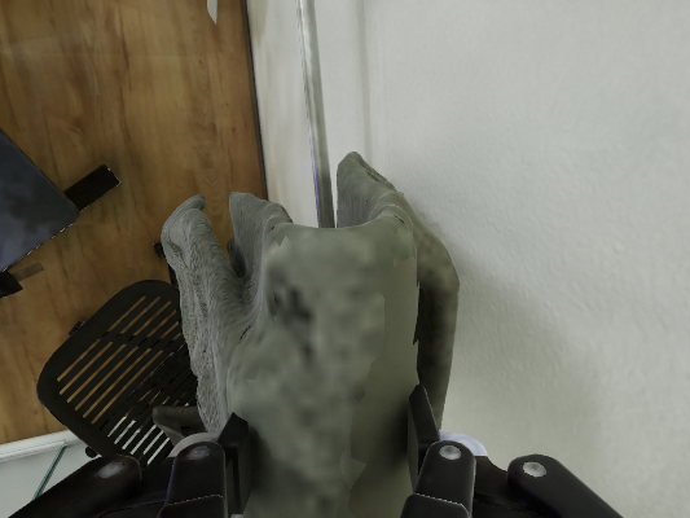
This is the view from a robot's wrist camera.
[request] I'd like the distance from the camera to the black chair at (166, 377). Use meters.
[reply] 1.099 meters
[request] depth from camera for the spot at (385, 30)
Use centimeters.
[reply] 41.7 centimeters
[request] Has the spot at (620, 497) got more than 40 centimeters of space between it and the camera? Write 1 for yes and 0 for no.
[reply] 0
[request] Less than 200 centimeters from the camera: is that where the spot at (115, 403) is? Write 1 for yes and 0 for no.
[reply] 1
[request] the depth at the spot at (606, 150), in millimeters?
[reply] 200 millimeters
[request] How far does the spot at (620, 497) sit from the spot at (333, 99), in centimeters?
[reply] 55.6 centimeters
